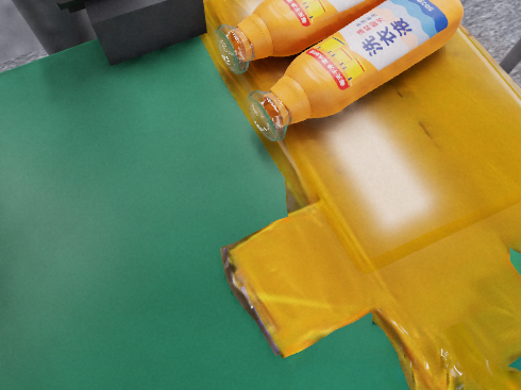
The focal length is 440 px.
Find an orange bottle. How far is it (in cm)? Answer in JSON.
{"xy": [313, 84], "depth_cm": 48.7}
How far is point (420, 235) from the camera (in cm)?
47.7
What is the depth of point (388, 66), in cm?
51.2
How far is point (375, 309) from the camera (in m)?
0.446
